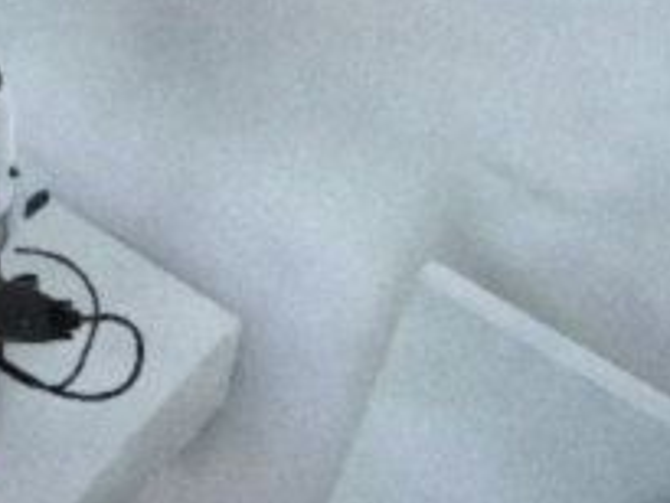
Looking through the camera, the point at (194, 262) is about 1.36 meters away.
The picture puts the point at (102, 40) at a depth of 1.24 meters.
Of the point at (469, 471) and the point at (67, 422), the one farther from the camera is the point at (67, 422).
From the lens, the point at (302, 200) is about 1.22 meters away.
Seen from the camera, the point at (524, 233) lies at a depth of 1.11 meters.
